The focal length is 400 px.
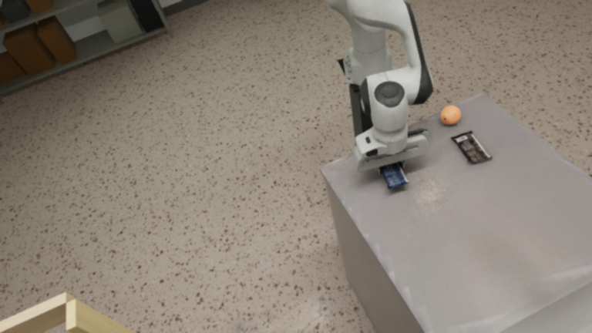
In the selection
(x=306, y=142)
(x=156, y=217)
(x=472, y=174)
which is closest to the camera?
(x=472, y=174)

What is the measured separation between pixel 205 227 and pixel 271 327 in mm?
707

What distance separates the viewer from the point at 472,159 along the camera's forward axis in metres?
1.13

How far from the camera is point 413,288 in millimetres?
943

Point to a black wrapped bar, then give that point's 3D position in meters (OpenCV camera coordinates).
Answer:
[471, 153], at (0.505, -0.037, 1.141)

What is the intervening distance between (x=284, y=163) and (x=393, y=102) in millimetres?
1560

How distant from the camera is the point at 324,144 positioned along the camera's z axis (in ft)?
8.06

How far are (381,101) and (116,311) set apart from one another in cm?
179.4

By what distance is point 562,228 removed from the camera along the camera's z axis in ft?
3.17

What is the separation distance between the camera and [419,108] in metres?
2.50

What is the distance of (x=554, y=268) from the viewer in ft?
2.99

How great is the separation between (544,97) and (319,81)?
4.649 ft

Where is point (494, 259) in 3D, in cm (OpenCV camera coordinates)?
(47.6, 22.3, 95.0)

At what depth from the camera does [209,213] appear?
7.503 ft

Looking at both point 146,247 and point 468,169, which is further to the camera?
point 146,247

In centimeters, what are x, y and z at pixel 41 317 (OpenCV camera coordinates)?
(-24.5, 14.6, 38.2)

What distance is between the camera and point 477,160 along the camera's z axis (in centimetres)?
112.4

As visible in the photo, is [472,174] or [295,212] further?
[295,212]
